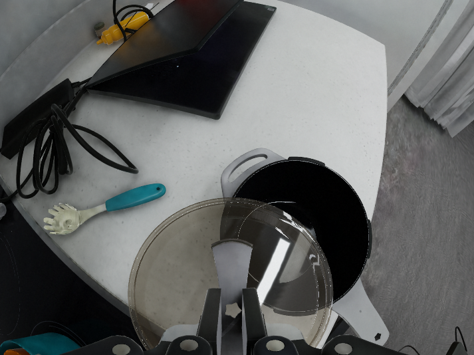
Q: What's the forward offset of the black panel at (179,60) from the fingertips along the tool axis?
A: 0.201 m
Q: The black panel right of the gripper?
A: no
